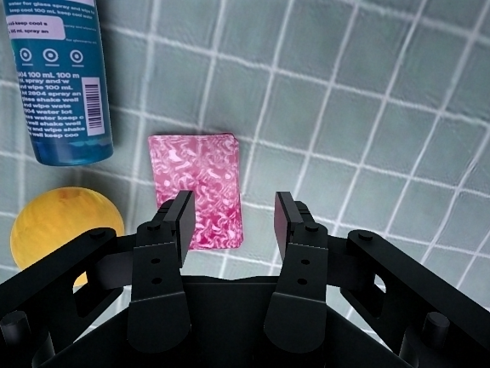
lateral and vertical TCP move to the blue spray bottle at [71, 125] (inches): left: 3.5, up: 1.5
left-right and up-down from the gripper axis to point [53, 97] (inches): left: 3.7, up: 2.1
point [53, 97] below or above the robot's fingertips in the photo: above
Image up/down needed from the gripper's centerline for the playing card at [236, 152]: up
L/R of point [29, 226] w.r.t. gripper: left
